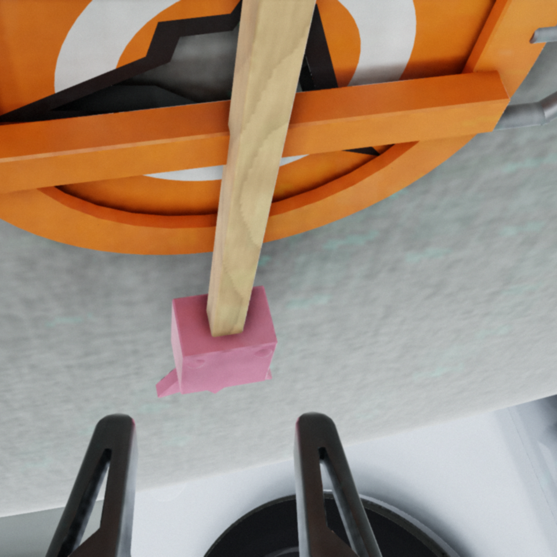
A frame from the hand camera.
Query: left or right to line up w/ pixel x=347, y=186?
Result: right
Query: Does the orange hoop at x=425, y=133 appear on the left or right relative to the tool tip?
Result: right
Query: Would you say pixel x=452, y=253 is left or right of the gripper?
Result: right
Query: Determine whether the gripper is lined up with pixel x=355, y=44 to a tolerance of 30 mm. Yes or no?
Result: No
Query: How far away along the pointing direction is the orange hoop at x=425, y=133 from the gripper fingertips? I need it in mm. Digits only.
Result: 5
Query: Pixel x=452, y=253: still ahead of the fingertips after they advance 100 mm in the direction they face? Yes or no?
Result: No
